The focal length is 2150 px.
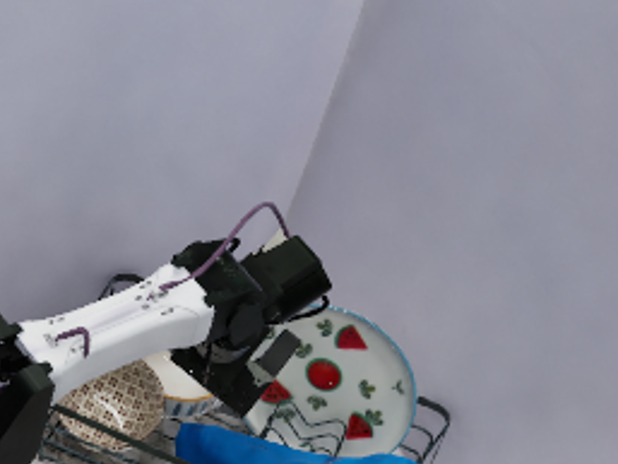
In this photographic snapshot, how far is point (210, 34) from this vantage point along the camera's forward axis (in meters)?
2.191

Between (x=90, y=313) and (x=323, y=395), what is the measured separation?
534 millimetres

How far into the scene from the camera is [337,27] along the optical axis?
231.7cm

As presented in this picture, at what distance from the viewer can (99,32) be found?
2085mm

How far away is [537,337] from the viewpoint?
222.7 cm

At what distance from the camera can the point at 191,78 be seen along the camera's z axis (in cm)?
222.2

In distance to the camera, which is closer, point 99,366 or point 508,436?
point 99,366

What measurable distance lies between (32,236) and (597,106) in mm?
604

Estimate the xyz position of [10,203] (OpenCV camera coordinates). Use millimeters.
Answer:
(-303, -29, 2186)

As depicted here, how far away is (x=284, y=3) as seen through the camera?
2.230 m

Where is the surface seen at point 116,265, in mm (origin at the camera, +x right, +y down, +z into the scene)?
(-212, 37, 2377)

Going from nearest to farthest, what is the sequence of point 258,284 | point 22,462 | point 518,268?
point 22,462 → point 258,284 → point 518,268

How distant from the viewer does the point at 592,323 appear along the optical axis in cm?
215.8

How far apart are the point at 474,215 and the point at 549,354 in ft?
0.548

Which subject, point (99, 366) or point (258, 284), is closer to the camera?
point (99, 366)

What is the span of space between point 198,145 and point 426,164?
0.246 m

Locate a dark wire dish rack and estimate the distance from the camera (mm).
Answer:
[46, 441], 2233 mm

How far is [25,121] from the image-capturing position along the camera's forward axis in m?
2.110
